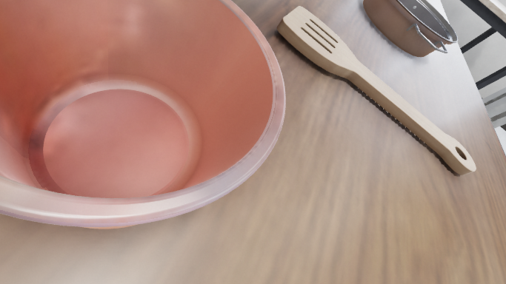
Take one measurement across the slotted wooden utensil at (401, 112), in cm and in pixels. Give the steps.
Actual size: about 14.7 cm
Opposite edges: (285, 15), (472, 171)
Size in pixels = sqrt((472 - 285)^2 + (171 - 15)^2) = 244 px
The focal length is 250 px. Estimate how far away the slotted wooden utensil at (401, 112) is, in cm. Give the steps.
Distance from the camera = focal length * actual size / size in pixels = 250 * 14.7 / 244 = 15.1 cm
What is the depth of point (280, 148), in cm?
10.2
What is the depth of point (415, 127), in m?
0.152
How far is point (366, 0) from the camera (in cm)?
24.6
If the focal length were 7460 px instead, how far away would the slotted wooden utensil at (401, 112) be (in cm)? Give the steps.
Distance from the camera = focal length * actual size / size in pixels = 7460 * 14.7 / 244 = 449.4 cm
